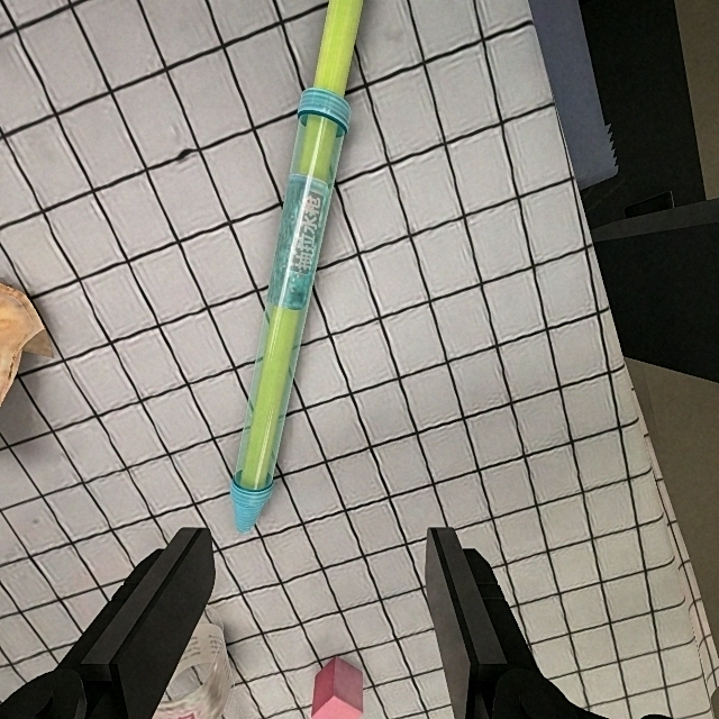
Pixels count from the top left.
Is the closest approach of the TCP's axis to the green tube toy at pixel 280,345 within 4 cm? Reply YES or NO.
NO
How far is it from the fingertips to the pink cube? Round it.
Roughly 30 cm
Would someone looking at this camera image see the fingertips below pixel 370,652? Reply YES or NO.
NO
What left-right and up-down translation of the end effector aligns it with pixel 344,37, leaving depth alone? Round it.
Right 0 cm; up 21 cm
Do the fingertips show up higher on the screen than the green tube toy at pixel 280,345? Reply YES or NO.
NO
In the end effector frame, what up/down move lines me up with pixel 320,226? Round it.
Up 11 cm
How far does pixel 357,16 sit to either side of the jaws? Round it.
Right 1 cm
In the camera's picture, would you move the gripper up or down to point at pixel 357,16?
Up
